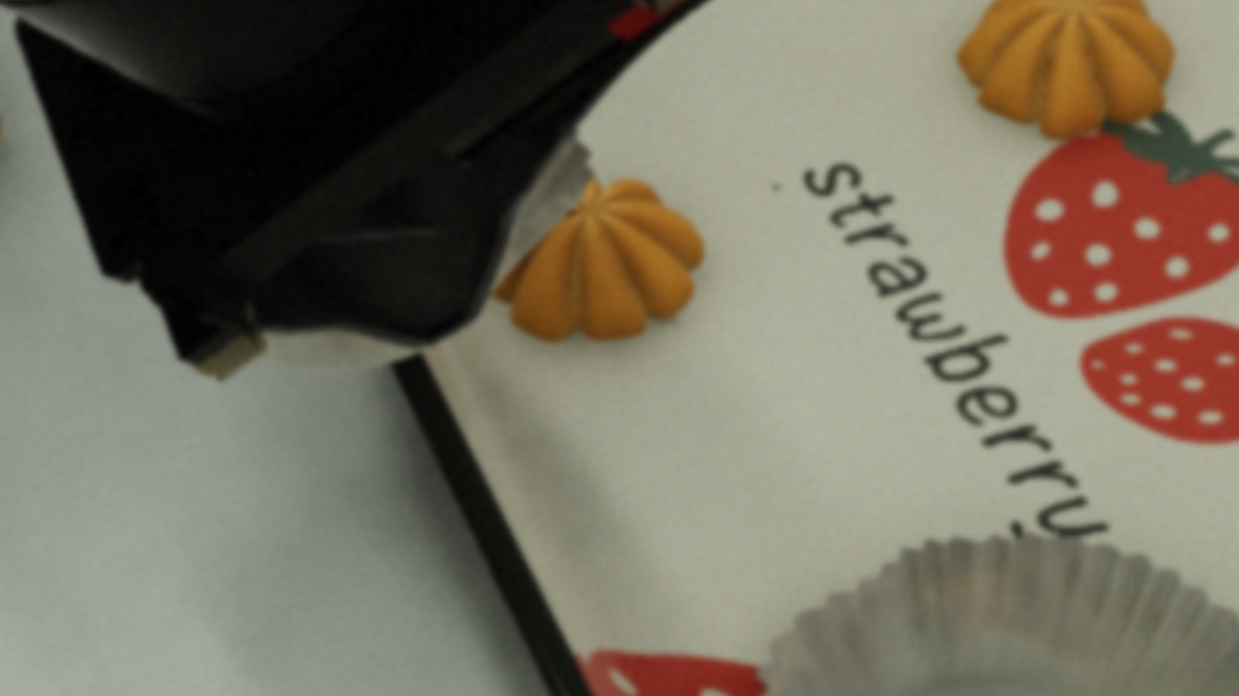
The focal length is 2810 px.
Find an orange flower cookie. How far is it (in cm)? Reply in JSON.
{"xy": [1051, 50], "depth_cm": 58.4}
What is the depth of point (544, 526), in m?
0.520
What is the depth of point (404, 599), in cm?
52.3
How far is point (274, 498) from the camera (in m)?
0.543
